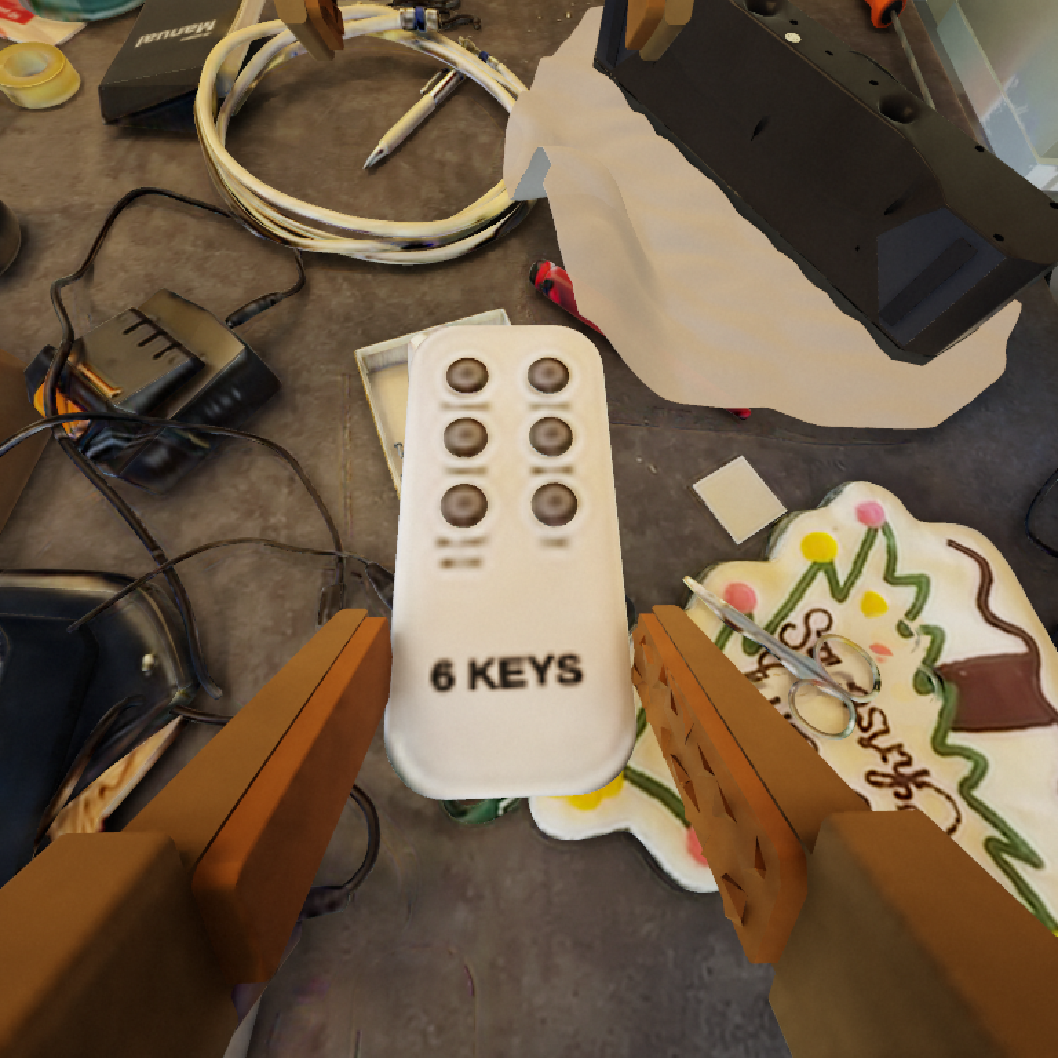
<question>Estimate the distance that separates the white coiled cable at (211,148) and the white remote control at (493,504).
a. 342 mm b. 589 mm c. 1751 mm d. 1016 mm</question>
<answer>a. 342 mm</answer>
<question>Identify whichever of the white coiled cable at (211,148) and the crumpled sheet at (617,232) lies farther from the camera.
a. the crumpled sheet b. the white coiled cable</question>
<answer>b. the white coiled cable</answer>
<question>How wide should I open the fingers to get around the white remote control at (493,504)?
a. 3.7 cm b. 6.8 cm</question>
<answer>a. 3.7 cm</answer>
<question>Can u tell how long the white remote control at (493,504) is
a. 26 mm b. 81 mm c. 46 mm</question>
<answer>b. 81 mm</answer>
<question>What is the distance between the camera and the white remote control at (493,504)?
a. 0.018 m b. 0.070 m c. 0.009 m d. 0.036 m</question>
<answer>b. 0.070 m</answer>
